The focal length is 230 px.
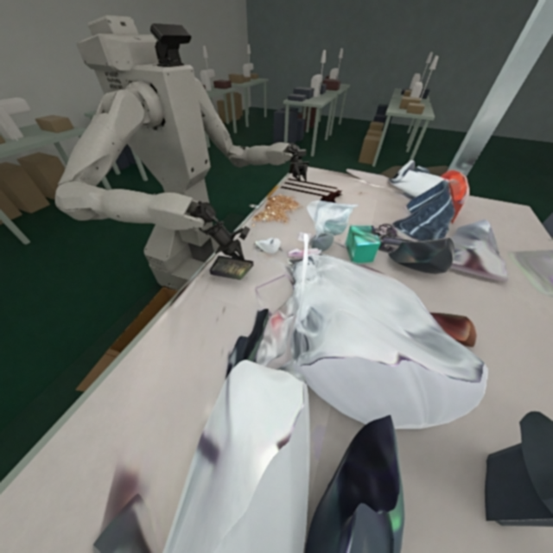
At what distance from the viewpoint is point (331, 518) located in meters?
0.37

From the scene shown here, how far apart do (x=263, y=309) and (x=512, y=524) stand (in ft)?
2.31

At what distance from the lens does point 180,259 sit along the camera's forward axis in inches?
64.38

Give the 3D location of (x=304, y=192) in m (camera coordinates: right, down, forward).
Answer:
(0.171, -0.513, 1.414)

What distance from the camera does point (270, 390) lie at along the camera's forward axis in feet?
1.50

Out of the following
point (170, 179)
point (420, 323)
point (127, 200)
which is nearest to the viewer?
point (420, 323)

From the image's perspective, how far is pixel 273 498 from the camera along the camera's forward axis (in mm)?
331

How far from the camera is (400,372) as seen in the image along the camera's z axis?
1.460 feet

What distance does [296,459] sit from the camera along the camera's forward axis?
14.82 inches

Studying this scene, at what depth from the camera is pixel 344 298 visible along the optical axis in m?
0.69

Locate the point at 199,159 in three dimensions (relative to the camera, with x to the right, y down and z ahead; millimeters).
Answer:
(-399, -604, 1198)

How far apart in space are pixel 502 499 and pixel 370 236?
77.7 cm

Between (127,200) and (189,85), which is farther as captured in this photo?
(189,85)

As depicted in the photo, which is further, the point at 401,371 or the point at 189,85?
the point at 189,85

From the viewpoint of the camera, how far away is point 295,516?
350 millimetres

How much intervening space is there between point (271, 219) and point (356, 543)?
109.5 centimetres

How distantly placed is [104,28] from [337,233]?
3.985ft
